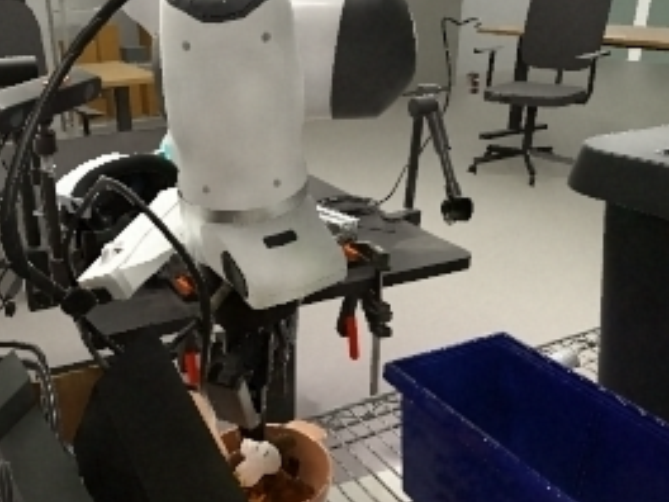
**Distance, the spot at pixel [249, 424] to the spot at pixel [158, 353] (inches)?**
The actual distance between the spot at pixel [249, 424] and the spot at pixel [158, 353] is close to 7.4 inches.

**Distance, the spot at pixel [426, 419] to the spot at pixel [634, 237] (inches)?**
The actual distance between the spot at pixel [426, 419] and the spot at pixel [634, 237] is close to 10.3 inches.

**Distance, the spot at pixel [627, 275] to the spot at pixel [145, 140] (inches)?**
The actual distance between the spot at pixel [627, 275] and the spot at pixel [145, 140] is close to 56.0 inches.

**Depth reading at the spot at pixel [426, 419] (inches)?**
The spot at pixel [426, 419] appears at a camera distance of 23.8 inches.

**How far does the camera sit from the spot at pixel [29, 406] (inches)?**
From the lens, the spot at pixel [29, 406] is about 11.1 inches away.

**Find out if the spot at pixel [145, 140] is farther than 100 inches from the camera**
No.

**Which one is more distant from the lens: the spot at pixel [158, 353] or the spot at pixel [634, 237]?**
Seen from the camera, of the spot at pixel [158, 353] and the spot at pixel [634, 237] the further one is the spot at pixel [634, 237].

